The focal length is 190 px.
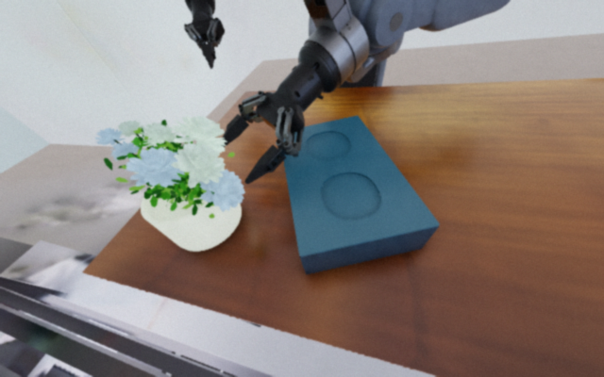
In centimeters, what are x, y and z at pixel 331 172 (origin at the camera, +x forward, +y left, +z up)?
(27.0, -4.1, 2.3)

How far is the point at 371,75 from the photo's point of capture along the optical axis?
64.7 centimetres

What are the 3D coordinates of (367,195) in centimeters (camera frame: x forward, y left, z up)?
(23.9, -8.1, -0.9)

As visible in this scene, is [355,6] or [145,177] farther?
[355,6]

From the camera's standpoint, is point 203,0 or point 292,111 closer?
point 292,111

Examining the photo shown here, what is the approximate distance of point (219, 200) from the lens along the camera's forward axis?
0.201m

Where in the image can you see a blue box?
(344,197)

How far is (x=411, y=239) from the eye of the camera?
21.6 cm

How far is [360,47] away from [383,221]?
223mm

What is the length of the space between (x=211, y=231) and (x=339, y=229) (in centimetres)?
16.8

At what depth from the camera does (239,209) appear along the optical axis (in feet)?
0.995

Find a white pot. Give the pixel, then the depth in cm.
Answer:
(191, 206), 25.2 cm

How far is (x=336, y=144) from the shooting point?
313 millimetres

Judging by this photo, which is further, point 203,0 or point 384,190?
point 203,0

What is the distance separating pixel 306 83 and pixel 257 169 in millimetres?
130

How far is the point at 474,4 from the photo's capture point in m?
0.271

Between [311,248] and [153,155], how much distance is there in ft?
0.597

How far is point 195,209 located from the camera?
0.746 ft

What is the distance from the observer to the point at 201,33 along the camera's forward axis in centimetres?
48.3
